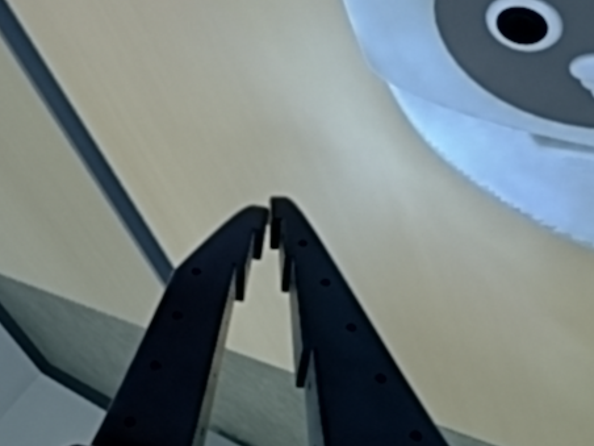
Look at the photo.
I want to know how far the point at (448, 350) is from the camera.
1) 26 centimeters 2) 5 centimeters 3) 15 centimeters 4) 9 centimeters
1)
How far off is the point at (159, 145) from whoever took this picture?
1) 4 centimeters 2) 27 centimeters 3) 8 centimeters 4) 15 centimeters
2)
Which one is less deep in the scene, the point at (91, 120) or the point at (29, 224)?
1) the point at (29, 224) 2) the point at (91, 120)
2)
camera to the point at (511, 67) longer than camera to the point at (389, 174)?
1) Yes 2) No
2)
